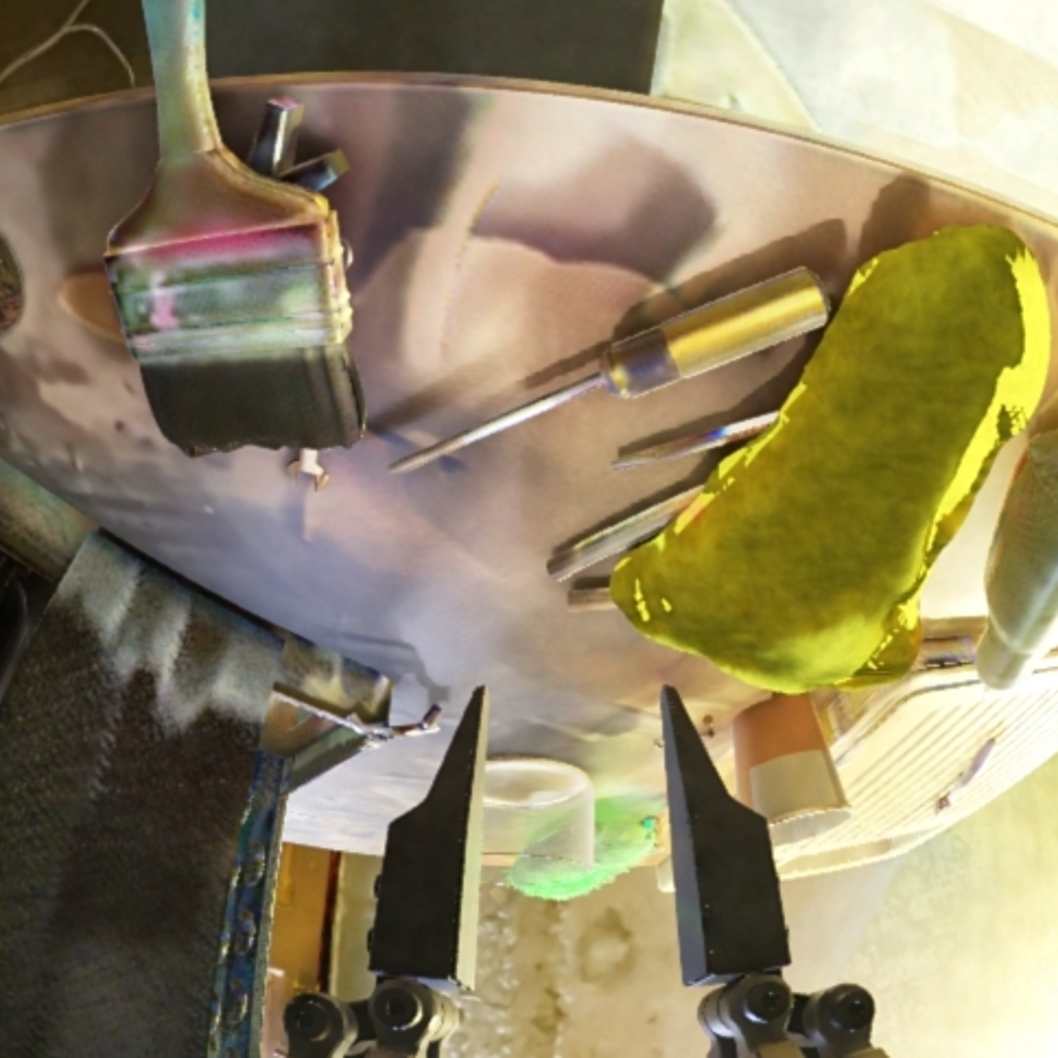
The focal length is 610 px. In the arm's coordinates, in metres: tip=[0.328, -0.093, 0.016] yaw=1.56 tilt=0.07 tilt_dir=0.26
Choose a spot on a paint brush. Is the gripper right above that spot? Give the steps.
Paint brush: pixel (202, 234)
Where the gripper would land: (562, 390)
Error right in the picture ≈ -0.098 m
Error up in the picture ≈ 0.071 m
Picture right, in the arm's axes = (cos(yaw), sin(yaw)) = (cos(1.56), sin(1.56)) = (0.011, 1.000)
Picture up, in the arm's axes = (-sin(yaw), cos(yaw)) = (-1.000, 0.011)
Move = error right × picture right + error up × picture up = -0.098 × (0.011, 1.000) + 0.071 × (-1.000, 0.011) = (-0.072, -0.097) m
Goal = tip + move = (0.328, -0.093) + (-0.072, -0.097) = (0.256, -0.190) m
Length of the move = √((-0.072)² + (-0.097)²) = 0.121 m
Lined up (within 0.02 m)? 0.121 ≥ 0.02, so no
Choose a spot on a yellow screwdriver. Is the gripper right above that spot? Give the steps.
Yellow screwdriver: pixel (635, 359)
Where the gripper would land: (562, 390)
Error right in the picture ≈ 0.021 m
Error up in the picture ≈ 0.021 m
Picture right, in the arm's axes = (cos(yaw), sin(yaw)) = (cos(1.56), sin(1.56)) = (0.011, 1.000)
Picture up, in the arm's axes = (-sin(yaw), cos(yaw)) = (-1.000, 0.011)
Move = error right × picture right + error up × picture up = 0.021 × (0.011, 1.000) + 0.021 × (-1.000, 0.011) = (-0.021, 0.021) m
Goal = tip + move = (0.328, -0.093) + (-0.021, 0.021) = (0.307, -0.072) m
Length of the move = √((-0.021)² + 0.021²) = 0.030 m
Lined up (within 0.02 m)? 0.030 ≥ 0.02, so no
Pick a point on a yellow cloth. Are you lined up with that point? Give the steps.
Yellow cloth: pixel (879, 436)
Where the gripper would land: (562, 390)
Error right in the picture ≈ 0.093 m
Error up in the picture ≈ 0.012 m (measured parallel to the ground, though from here the point appears below the landing spot)
Picture right, in the arm's axes = (cos(yaw), sin(yaw)) = (cos(1.56), sin(1.56)) = (0.011, 1.000)
Picture up, in the arm's axes = (-sin(yaw), cos(yaw)) = (-1.000, 0.011)
Move = error right × picture right + error up × picture up = 0.093 × (0.011, 1.000) + 0.012 × (-1.000, 0.011) = (-0.011, 0.093) m
Goal = tip + move = (0.328, -0.093) + (-0.011, 0.093) = (0.317, 0.000) m
Length of the move = √((-0.011)² + 0.093²) = 0.094 m
Lined up (within 0.02 m)? 0.094 ≥ 0.02, so no
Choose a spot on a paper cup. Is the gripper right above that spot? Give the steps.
Paper cup: pixel (772, 774)
Where the gripper would land: (562, 390)
Error right in the picture ≈ 0.121 m
Error up in the picture ≈ -0.226 m
Picture right, in the arm's axes = (cos(yaw), sin(yaw)) = (cos(1.56), sin(1.56)) = (0.011, 1.000)
Picture up, in the arm's axes = (-sin(yaw), cos(yaw)) = (-1.000, 0.011)
Move = error right × picture right + error up × picture up = 0.121 × (0.011, 1.000) + (-0.226) × (-1.000, 0.011) = (0.227, 0.119) m
Goal = tip + move = (0.328, -0.093) + (0.227, 0.119) = (0.555, 0.026) m
Length of the move = √(0.227² + 0.119²) = 0.256 m
Lined up (within 0.02 m)? 0.256 ≥ 0.02, so no
